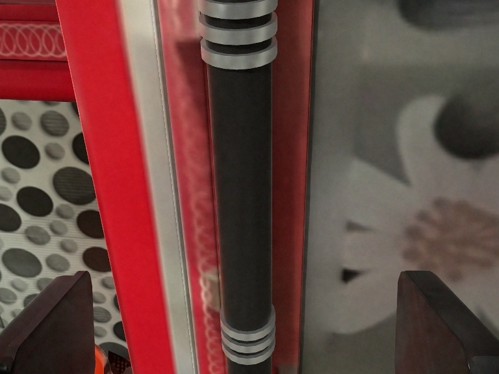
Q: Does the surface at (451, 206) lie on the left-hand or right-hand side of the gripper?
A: With respect to the fingers, the surface at (451, 206) is located on the right.
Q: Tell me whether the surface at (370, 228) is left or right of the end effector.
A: Compared with the jaws, the surface at (370, 228) is off to the right.
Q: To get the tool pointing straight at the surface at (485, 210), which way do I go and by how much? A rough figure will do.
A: In the plane normal to the approach direction, the tool must move to align with the surface at (485, 210) by 7 cm to the right and 1 cm up.
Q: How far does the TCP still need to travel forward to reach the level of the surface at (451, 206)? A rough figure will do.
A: For the fingertips to be even with the surface at (451, 206), the arm must advance 6 cm.
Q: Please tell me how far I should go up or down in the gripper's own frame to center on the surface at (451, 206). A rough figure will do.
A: In the gripper frame, the surface at (451, 206)'s up/down displacement from the approach line is 1 cm up.
